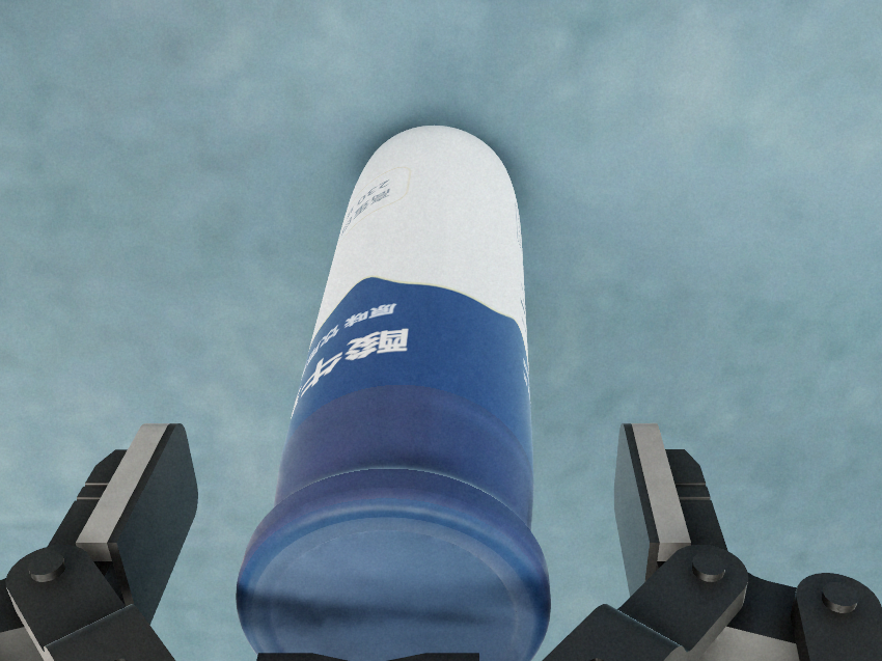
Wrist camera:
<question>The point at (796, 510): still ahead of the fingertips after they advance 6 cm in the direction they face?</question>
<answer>yes</answer>
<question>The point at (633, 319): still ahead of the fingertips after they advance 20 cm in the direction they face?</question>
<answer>no</answer>
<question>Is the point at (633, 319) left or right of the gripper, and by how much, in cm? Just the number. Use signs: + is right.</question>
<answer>6.6</answer>
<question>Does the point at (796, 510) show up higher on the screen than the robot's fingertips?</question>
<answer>no</answer>
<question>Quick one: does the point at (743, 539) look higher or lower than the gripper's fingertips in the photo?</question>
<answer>lower</answer>
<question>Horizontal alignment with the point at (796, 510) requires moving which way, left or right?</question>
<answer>right</answer>
